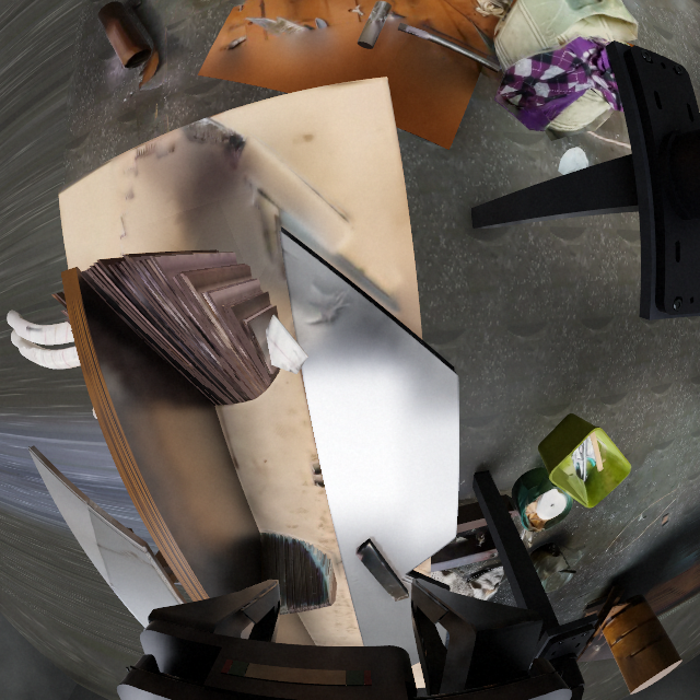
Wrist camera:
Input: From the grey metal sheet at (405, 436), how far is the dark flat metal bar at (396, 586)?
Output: 150 millimetres
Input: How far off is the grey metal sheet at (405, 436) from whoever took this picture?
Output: 215 millimetres
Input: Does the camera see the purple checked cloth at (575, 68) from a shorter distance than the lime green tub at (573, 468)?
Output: Yes
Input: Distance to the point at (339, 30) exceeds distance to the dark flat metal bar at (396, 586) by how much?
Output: 279 millimetres
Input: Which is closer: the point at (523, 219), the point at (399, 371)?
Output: The point at (399, 371)
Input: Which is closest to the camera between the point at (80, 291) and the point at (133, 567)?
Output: The point at (80, 291)
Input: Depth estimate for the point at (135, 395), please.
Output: 144 millimetres
